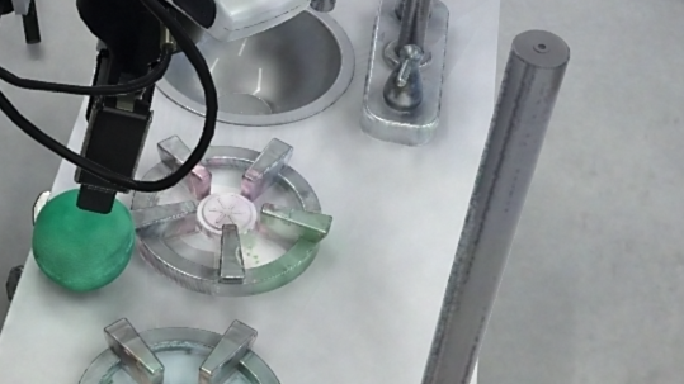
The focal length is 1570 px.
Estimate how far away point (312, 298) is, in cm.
102.9
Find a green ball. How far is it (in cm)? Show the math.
Location: (92, 237)
Edge pixels: (34, 226), (131, 255)
Apparent size = sqrt((131 - 34)^2 + (255 - 226)^2) = 101 px
Real size: about 6.5 cm
Distance = focal length * real size / apparent size = 1570 * 6.5 / 101 = 101.0 cm
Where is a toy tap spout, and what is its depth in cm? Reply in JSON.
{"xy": [414, 13], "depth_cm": 114.2}
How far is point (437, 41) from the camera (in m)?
1.20
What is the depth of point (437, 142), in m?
1.15
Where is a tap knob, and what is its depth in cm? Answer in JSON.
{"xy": [406, 91], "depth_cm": 112.5}
